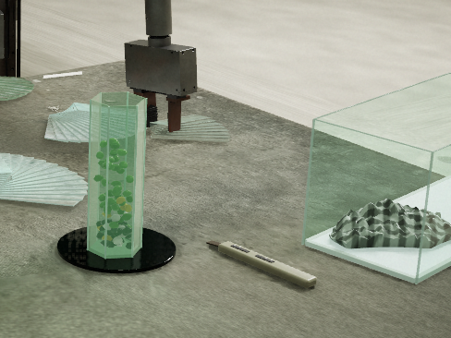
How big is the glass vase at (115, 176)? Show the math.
Physical size ≈ 24.0 cm
Endpoints: (113, 258), (118, 92)
Size in pixels = √((118 - 113)² + (258 - 92)²) = 166 px
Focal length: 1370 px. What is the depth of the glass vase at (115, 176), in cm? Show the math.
Depth = focal length · physical size / size in pixels = 1370 · 24.0 / 166 = 198.1 cm
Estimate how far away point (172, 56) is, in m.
2.45
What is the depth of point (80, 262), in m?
1.97
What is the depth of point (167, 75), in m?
2.47
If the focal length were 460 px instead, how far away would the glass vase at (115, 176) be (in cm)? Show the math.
Depth = focal length · physical size / size in pixels = 460 · 24.0 / 166 = 66.5 cm
